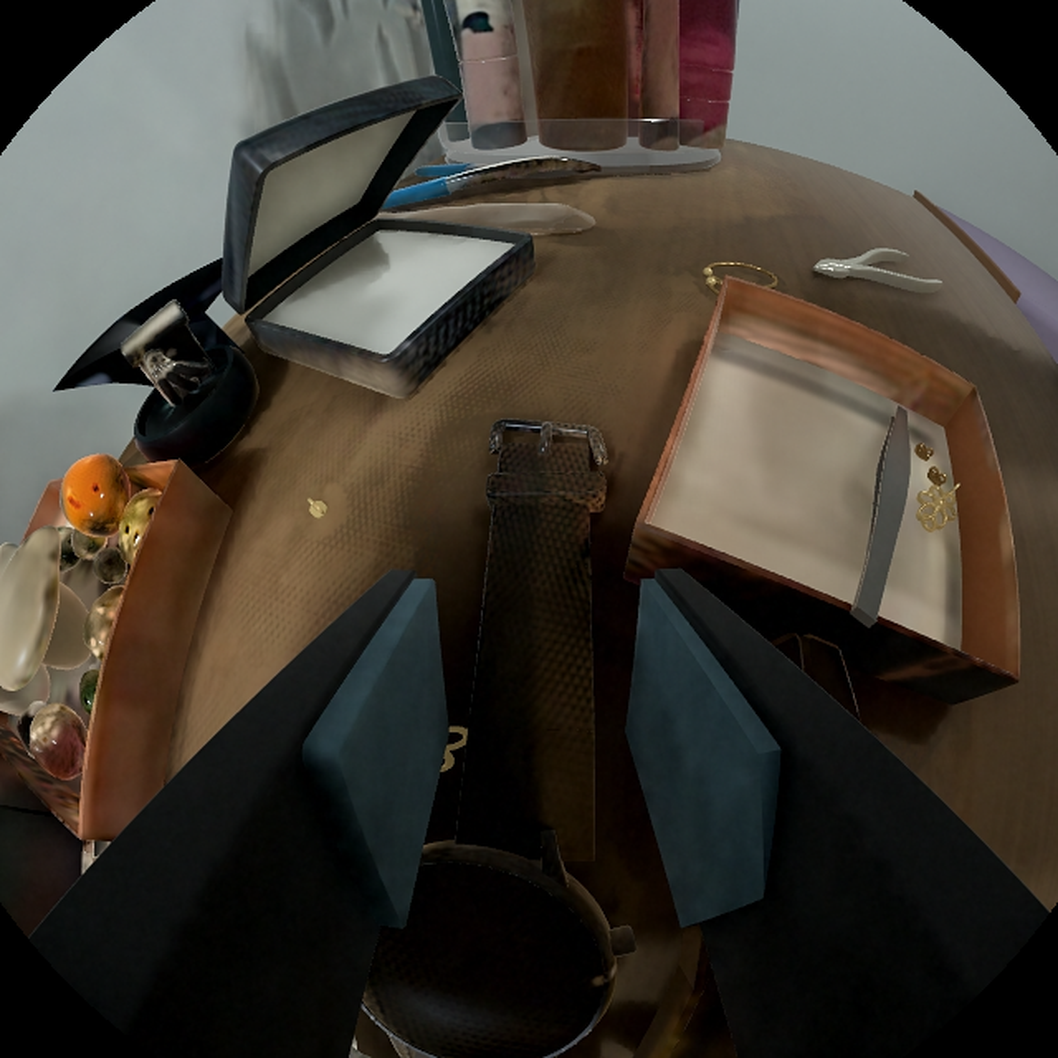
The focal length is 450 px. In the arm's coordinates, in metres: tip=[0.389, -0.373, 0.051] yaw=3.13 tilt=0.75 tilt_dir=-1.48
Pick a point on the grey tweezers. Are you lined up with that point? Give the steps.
Grey tweezers: pixel (893, 483)
Where the gripper would land if it went straight down: (539, 672)
Error right in the image ≈ 0.075 m
Error up in the image ≈ 0.027 m
Image right, in the arm's axes = (cos(yaw), sin(yaw)) = (cos(3.13), sin(3.13)) = (-1.000, 0.012)
Image up, in the arm's axes = (-sin(yaw), cos(yaw)) = (-0.012, -1.000)
Move = error right · image right + error up · image up = 0.075 · (-1.000, 0.012) + 0.027 · (-0.012, -1.000) = (-0.075, -0.026) m
New position = tip + move = (0.389, -0.373) + (-0.075, -0.026) = (0.314, -0.399) m
Length of the move = √((-0.075)² + (-0.026)²) = 0.079 m
Lined up (within 0.02 m)? 0.079 ≥ 0.02, so no
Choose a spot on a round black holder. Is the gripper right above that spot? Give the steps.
Round black holder: pixel (200, 412)
Where the gripper would land if it went straight down: (539, 672)
Error right in the image ≈ -0.097 m
Error up in the image ≈ 0.067 m
Image right, in the arm's axes = (cos(yaw), sin(yaw)) = (cos(3.13), sin(3.13)) = (-1.000, 0.012)
Image up, in the arm's axes = (-sin(yaw), cos(yaw)) = (-0.012, -1.000)
Move = error right · image right + error up · image up = -0.097 · (-1.000, 0.012) + 0.067 · (-0.012, -1.000) = (0.096, -0.068) m
New position = tip + move = (0.389, -0.373) + (0.096, -0.068) = (0.485, -0.441) m
Length of the move = √(0.096² + (-0.068)²) = 0.118 m
Lined up (within 0.02 m)? 0.118 ≥ 0.02, so no
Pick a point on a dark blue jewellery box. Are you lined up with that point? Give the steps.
Dark blue jewellery box: pixel (334, 162)
Where the gripper would land if it went straight down: (539, 672)
Error right in the image ≈ -0.059 m
Error up in the image ≈ 0.138 m
Image right, in the arm's axes = (cos(yaw), sin(yaw)) = (cos(3.13), sin(3.13)) = (-1.000, 0.012)
Image up, in the arm's axes = (-sin(yaw), cos(yaw)) = (-0.012, -1.000)
Move = error right · image right + error up · image up = -0.059 · (-1.000, 0.012) + 0.138 · (-0.012, -1.000) = (0.057, -0.139) m
New position = tip + move = (0.389, -0.373) + (0.057, -0.139) = (0.446, -0.512) m
Length of the move = √(0.057² + (-0.139)²) = 0.150 m
Lined up (within 0.02 m)? 0.150 ≥ 0.02, so no
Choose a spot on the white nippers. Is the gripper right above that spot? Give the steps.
White nippers: pixel (863, 262)
Where the gripper would land if it went straight down: (539, 672)
Error right in the image ≈ 0.156 m
Error up in the image ≈ 0.162 m
Image right, in the arm's axes = (cos(yaw), sin(yaw)) = (cos(3.13), sin(3.13)) = (-1.000, 0.012)
Image up, in the arm's axes = (-sin(yaw), cos(yaw)) = (-0.012, -1.000)
Move = error right · image right + error up · image up = 0.156 · (-1.000, 0.012) + 0.162 · (-0.012, -1.000) = (-0.158, -0.160) m
New position = tip + move = (0.389, -0.373) + (-0.158, -0.160) = (0.231, -0.533) m
Length of the move = √((-0.158)² + (-0.160)²) = 0.225 m
Lined up (within 0.02 m)? 0.225 ≥ 0.02, so no
